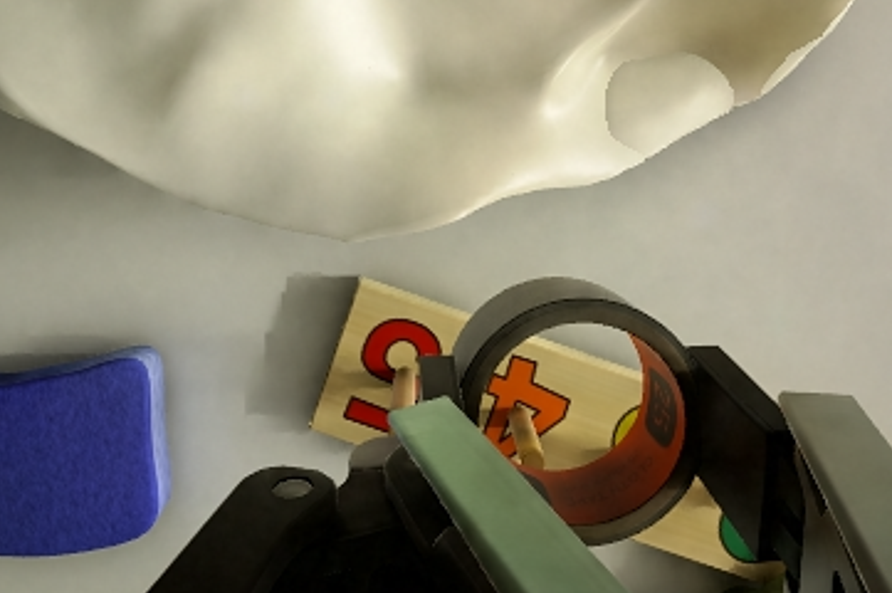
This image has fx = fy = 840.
lateral and vertical TCP move to the blue block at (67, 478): left: 0.145 metres, down: 0.083 metres
remaining stroke from fingertips to the blue block: 0.107 metres
